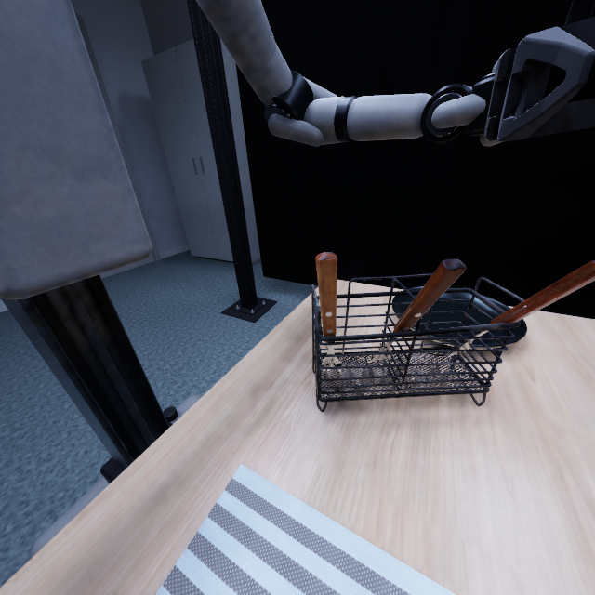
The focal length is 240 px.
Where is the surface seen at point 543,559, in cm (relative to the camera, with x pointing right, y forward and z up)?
(18.8, 18.3, -20.0)

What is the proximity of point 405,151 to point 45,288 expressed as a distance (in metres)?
1.331

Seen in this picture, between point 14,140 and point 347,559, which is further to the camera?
point 14,140

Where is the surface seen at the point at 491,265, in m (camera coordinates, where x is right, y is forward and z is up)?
(0.926, 1.143, 0.153)

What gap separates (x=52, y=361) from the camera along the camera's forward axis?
0.400 metres

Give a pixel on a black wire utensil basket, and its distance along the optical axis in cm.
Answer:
(473, 328), 23.5 cm

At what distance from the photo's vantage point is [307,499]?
0.733 ft

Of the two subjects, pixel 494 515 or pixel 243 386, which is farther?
pixel 243 386

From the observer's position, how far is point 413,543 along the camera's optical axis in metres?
0.194

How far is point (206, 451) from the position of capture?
0.267 m

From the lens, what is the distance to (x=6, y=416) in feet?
3.366

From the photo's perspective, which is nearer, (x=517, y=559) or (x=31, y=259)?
(x=517, y=559)

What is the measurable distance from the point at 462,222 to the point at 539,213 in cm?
26.1

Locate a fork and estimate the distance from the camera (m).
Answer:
[411, 317], 0.222 m

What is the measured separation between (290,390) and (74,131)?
390mm

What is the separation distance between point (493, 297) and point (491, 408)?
45.99 inches

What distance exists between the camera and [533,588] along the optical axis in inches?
6.71

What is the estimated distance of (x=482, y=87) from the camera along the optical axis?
10.76 inches

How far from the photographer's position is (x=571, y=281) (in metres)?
0.187
